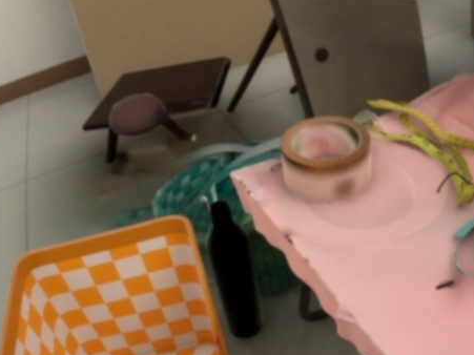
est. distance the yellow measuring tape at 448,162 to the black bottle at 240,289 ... 12.8 in
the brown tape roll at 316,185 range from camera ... 17.7 in
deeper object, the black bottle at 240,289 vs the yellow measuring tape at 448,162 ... The black bottle
